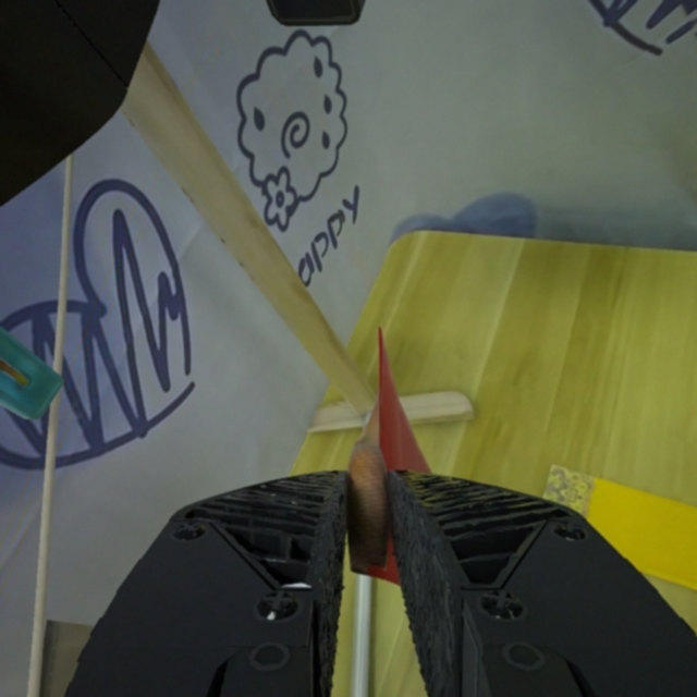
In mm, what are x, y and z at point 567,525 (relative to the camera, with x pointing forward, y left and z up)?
(77, -33, -27)

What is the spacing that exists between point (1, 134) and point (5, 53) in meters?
0.012

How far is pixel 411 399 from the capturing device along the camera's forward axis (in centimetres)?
57.7

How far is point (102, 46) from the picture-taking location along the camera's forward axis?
0.091 m

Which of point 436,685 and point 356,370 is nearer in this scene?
point 436,685

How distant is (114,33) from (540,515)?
4.47 inches

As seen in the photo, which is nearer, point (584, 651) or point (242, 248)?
point (584, 651)

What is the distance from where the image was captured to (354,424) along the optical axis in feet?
1.913

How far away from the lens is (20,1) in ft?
0.248

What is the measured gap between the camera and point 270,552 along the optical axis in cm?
7.7

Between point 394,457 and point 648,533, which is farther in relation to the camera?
point 648,533

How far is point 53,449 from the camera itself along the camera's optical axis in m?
0.142

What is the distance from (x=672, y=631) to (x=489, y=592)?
0.019 meters

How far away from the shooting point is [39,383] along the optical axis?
119 mm

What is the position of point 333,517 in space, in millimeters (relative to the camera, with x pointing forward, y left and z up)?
(82, 2, -27)

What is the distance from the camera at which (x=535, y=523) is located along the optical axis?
0.081 metres

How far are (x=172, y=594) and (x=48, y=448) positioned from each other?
102 mm
